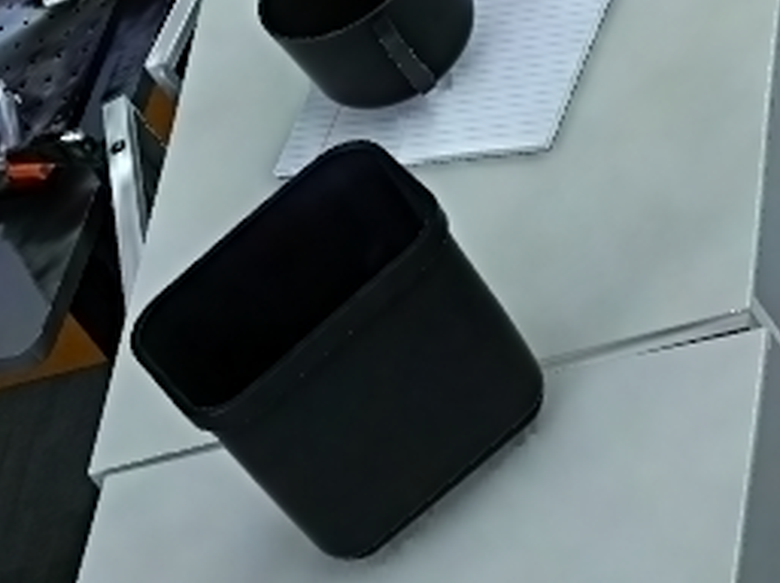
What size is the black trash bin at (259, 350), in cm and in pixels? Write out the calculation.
Real span ≈ 19.7 cm
Edge pixels: (239, 224), (460, 482)
Span in pixels = √((460 - 239)² + (482 - 224)²) = 340 px
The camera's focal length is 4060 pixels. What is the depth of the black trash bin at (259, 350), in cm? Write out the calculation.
Distance from the camera = focal length × real span / span in pixels = 4060 × 19.7 / 340 = 235.2 cm
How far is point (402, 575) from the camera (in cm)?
236.5
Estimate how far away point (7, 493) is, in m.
4.41
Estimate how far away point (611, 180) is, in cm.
250.7
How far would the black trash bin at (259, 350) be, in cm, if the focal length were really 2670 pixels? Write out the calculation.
Distance from the camera = focal length × real span / span in pixels = 2670 × 19.7 / 340 = 154.7 cm
